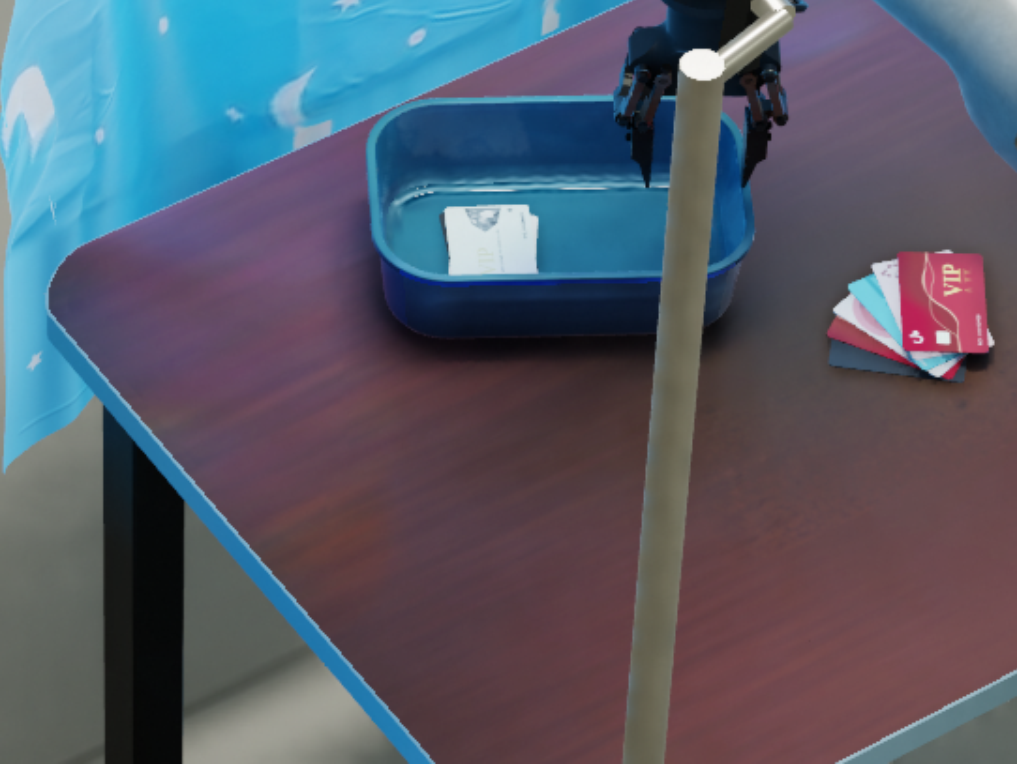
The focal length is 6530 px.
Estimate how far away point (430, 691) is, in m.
3.882
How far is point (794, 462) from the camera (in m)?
4.025
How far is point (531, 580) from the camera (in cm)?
394.7
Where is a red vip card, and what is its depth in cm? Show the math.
Location: (935, 291)
Edges: (901, 304), (984, 299)
Size in the image = √((984 − 901)² + (304 − 299)²) = 83 px
Physical size ≈ 5.4 cm
Distance = focal length × physical size / size in the image = 6530 × 5.4 / 83 = 424.8 cm
